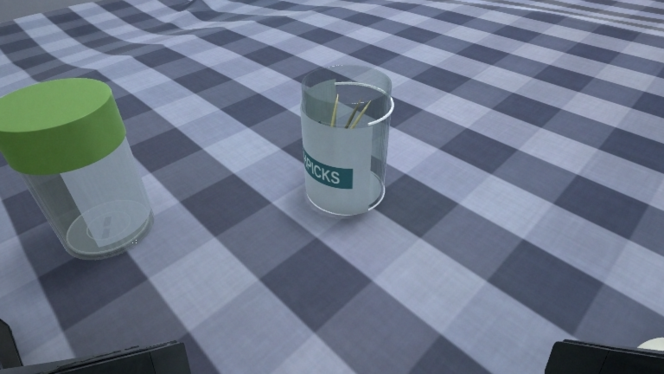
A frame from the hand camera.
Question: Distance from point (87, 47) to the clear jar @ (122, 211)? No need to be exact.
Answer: around 41 cm

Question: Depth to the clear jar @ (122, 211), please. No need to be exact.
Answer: around 21 cm

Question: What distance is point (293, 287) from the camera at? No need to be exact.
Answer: around 20 cm

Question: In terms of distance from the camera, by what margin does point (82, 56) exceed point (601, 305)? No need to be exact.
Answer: around 29 cm

